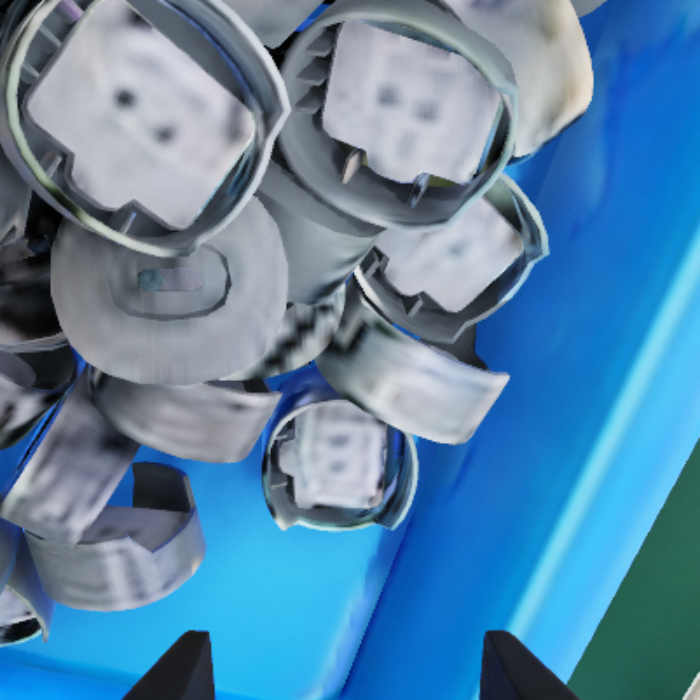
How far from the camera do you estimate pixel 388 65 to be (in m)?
0.108

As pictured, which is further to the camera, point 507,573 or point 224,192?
point 507,573

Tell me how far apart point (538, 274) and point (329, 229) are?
0.045 metres

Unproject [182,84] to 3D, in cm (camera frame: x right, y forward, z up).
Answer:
(-1.7, 9.5, 2.7)

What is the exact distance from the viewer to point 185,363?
10.8cm

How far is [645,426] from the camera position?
127mm

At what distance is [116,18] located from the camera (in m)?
0.091

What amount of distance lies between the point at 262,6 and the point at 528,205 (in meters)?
0.048

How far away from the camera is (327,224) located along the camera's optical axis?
0.367 feet

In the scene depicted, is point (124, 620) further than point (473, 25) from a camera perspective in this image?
Yes

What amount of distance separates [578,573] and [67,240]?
0.086 metres

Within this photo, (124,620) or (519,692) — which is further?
(124,620)

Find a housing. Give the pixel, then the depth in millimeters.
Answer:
[116,145], 93 millimeters

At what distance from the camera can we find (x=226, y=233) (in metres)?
0.106

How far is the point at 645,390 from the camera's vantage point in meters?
0.124

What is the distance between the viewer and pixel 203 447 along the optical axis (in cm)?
13.1

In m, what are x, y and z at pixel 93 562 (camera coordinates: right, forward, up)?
(-0.039, 0.136, -0.032)
